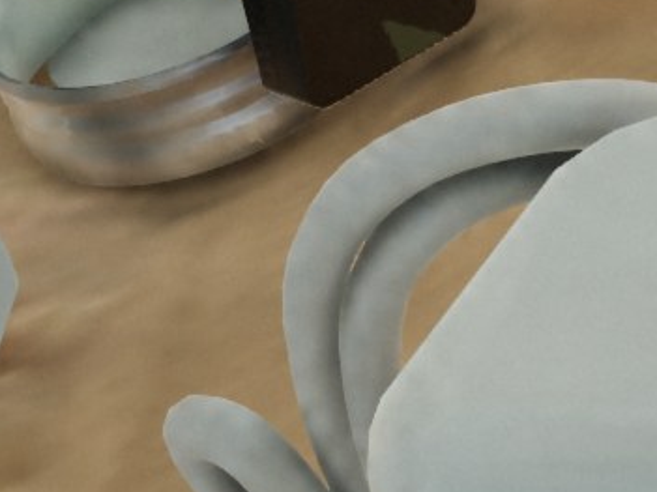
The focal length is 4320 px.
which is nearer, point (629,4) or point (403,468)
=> It looks like point (403,468) is nearer.
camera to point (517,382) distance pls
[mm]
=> 158 millimetres.
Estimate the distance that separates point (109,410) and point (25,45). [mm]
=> They're about 56 millimetres apart.
